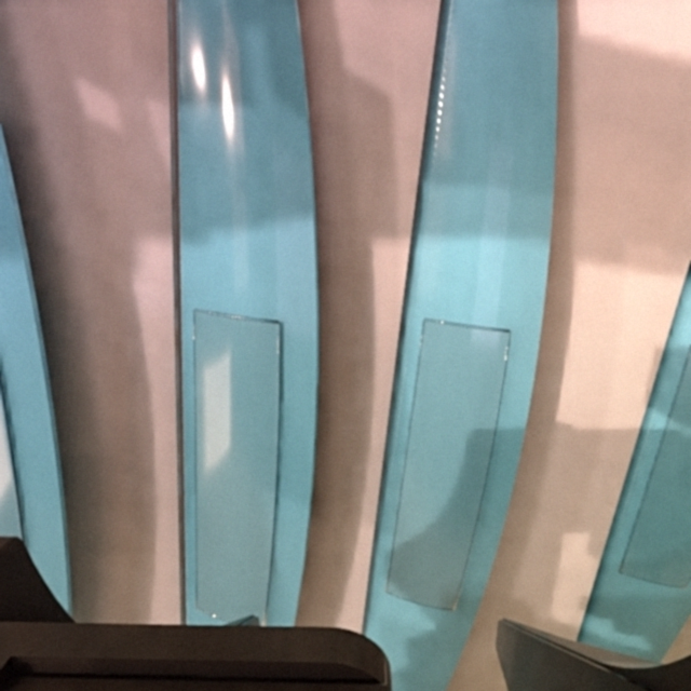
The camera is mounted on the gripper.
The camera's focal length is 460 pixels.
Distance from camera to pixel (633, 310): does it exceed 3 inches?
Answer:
Yes.
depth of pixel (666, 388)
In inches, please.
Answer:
7.9 inches.
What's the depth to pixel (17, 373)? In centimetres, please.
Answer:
13.3 centimetres.
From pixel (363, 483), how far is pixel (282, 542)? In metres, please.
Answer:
0.040 metres.
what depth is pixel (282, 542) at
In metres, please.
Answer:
0.168 metres.
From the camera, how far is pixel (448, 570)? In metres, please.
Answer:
0.189 metres.
